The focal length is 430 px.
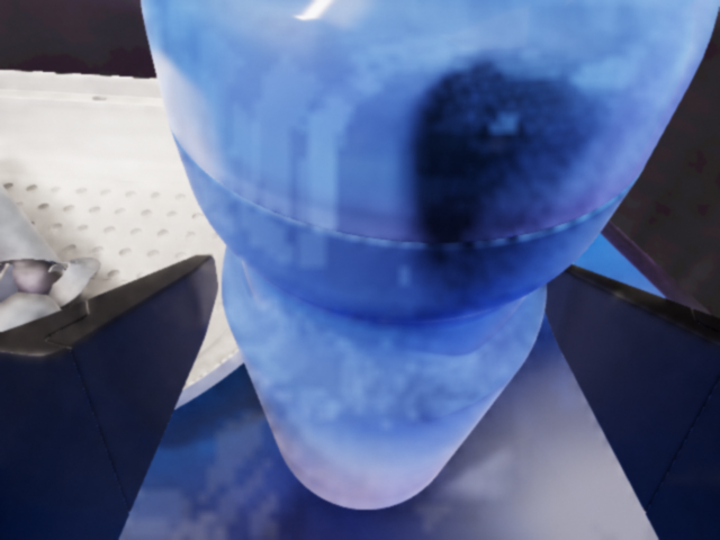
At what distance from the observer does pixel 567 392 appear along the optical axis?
0.672ft

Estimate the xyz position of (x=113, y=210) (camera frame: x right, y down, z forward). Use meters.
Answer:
(-0.153, -0.037, 0.264)

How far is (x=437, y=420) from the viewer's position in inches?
3.17

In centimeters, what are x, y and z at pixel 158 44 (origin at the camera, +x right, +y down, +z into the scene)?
(-2.0, -2.3, 4.3)

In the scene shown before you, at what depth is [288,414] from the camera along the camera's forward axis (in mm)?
92

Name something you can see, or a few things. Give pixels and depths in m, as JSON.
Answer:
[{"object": "blue water bottle", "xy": [351, 383], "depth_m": 0.073}]

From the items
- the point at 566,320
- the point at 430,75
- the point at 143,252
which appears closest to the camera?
the point at 430,75

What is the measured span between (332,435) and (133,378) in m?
0.04

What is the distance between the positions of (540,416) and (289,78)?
0.668 ft

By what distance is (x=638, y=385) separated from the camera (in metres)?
0.08

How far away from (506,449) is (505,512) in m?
0.03

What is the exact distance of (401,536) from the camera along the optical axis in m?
0.17

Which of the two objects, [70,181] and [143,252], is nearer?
[143,252]

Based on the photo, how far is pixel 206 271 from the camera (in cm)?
10.3

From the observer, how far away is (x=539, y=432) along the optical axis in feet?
0.63

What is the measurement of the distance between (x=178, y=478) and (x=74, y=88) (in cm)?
24.9

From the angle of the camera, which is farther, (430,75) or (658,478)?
(658,478)

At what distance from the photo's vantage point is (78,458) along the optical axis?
63 mm
